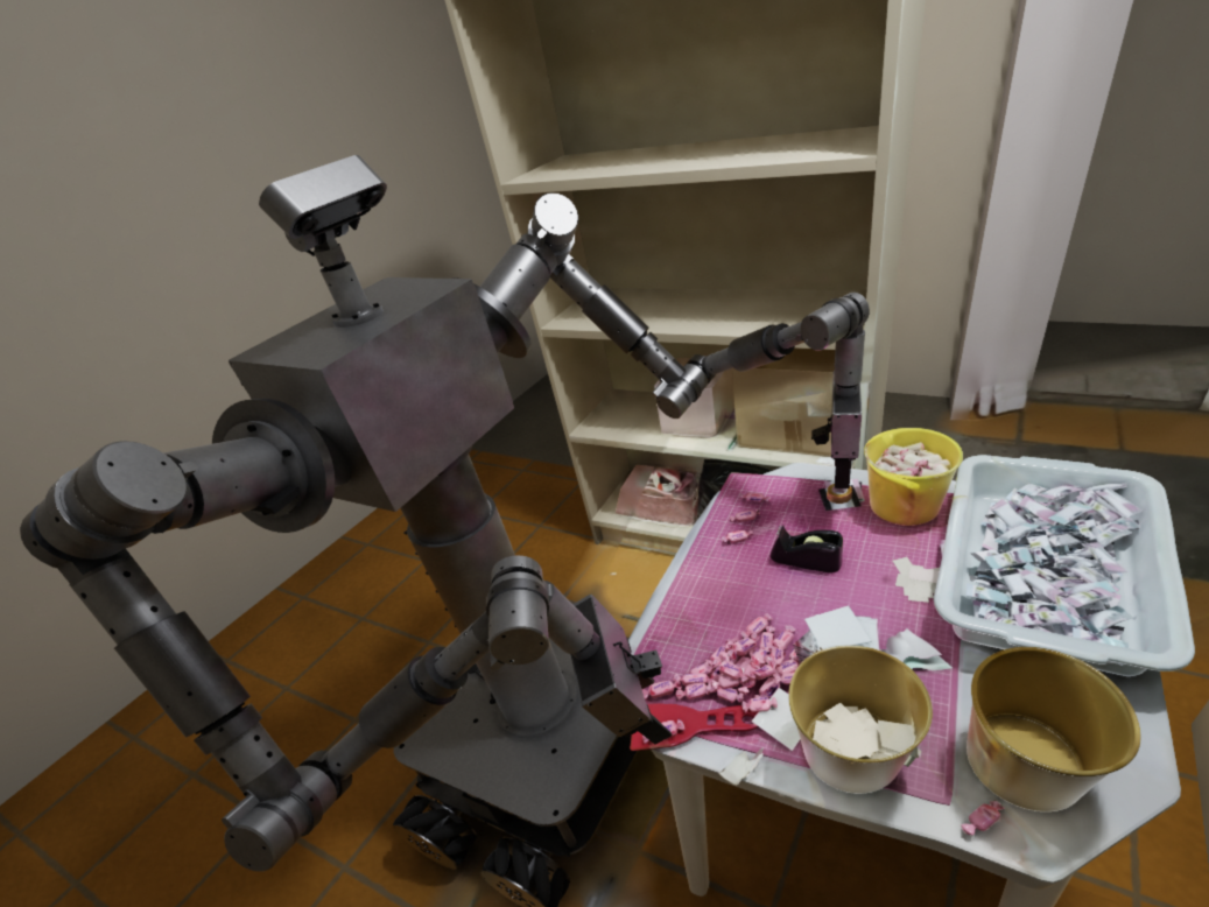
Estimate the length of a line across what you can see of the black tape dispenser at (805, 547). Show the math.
True size ~ 11.2 cm
Opposite edges: (774, 542), (842, 553)
Size in pixels = sqrt((842 - 774)**2 + (553 - 542)**2) = 69 px
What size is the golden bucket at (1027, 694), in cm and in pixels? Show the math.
True size ~ 18.1 cm
Opposite edges: (974, 771), (1105, 676)
Size in pixels = sqrt((1105 - 974)**2 + (771 - 676)**2) = 162 px
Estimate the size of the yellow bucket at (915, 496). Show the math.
True size ~ 18.0 cm
Opposite edges: (913, 428), (913, 525)
Size in pixels = 525 - 428 = 97 px
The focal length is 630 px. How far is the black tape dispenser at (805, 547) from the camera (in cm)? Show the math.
Distance from the camera = focal length * true size / size in pixels = 630 * 11.2 / 69 = 102.3 cm
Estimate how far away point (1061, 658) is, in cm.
73.5
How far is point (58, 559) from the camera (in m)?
0.596
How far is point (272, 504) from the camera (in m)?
0.738
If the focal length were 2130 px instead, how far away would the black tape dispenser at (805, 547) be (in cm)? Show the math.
Distance from the camera = focal length * true size / size in pixels = 2130 * 11.2 / 69 = 345.7 cm
